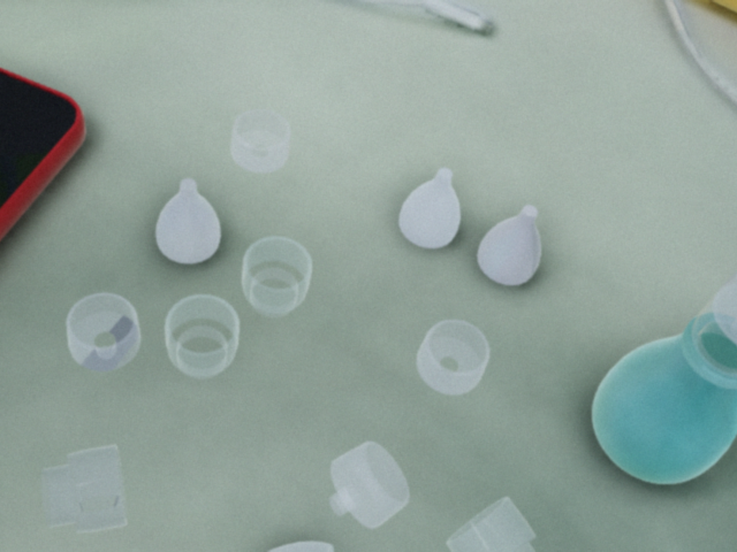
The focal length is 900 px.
### If I drew a straight line from the clear connector located at <71, 496> to the teal bulb located at <646, 431>, how long would it be in inches?
Roughly 5.7 inches.

### How far are the small translucent plastic fitting located at <470, 345> and the spot at <268, 511> from each other in inches?
About 3.2 inches, straight-line.

### Compute the depth of the clear connector located at <71, 496> in camera coordinates. In inches, please.
About 8.3 inches.

### Tell me the distance from the camera to the spot at <268, 511>. In inches, please.
Close to 9.2 inches.

### Would you say the small translucent plastic fitting located at <470, 345> or the teal bulb located at <646, 431> is farther from the camera?
Looks like the small translucent plastic fitting.

### Is the camera closer to the spot at <0, 166> than to the spot at <266, 538>? Yes or no?
No

### Estimate depth: the spot at <171, 211>. In inches, please.
Maybe 10.4 inches.

